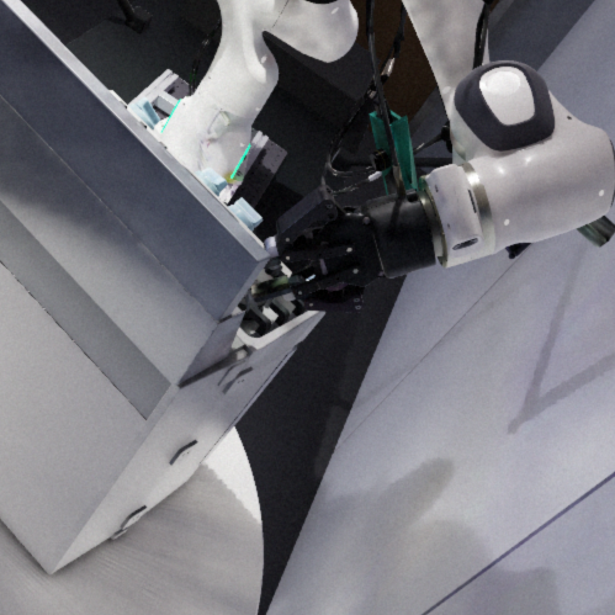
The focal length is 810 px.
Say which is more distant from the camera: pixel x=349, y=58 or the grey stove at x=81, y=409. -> Probably pixel x=349, y=58.
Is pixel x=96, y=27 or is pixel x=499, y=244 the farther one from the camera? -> Farther: pixel x=96, y=27
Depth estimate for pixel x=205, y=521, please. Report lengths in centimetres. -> Close to 108.6 cm.
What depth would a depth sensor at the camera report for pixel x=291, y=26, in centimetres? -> 130.5 cm from the camera.
